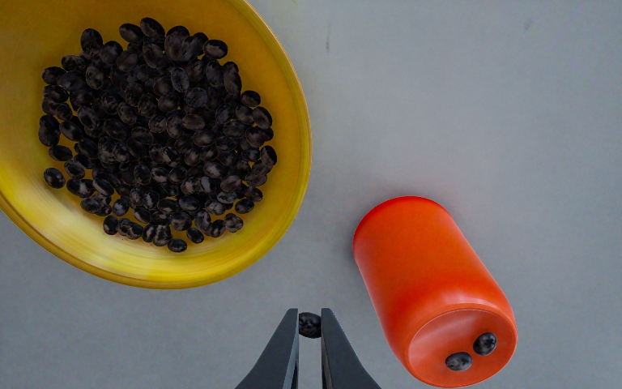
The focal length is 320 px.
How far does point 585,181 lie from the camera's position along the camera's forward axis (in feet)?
0.65

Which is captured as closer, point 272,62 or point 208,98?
point 272,62

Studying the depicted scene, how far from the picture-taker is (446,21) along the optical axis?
0.539 ft

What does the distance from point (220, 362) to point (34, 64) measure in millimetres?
231

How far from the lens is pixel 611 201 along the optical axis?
0.20 meters

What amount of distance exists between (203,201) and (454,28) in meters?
0.16

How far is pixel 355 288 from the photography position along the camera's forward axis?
22.9 cm

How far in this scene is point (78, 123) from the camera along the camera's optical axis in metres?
0.16

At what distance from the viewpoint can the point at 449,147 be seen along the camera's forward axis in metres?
0.19

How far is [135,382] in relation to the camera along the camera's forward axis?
265mm

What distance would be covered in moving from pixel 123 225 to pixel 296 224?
0.10m

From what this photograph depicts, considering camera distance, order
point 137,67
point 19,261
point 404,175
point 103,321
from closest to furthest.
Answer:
1. point 137,67
2. point 404,175
3. point 19,261
4. point 103,321

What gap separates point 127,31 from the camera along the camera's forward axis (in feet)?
0.46

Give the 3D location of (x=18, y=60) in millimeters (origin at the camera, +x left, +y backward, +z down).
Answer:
(129, -139, -59)

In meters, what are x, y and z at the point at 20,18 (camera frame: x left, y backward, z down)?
(0.118, -0.128, -0.072)

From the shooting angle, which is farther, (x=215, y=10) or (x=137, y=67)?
(x=137, y=67)

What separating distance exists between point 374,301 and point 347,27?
0.469 feet
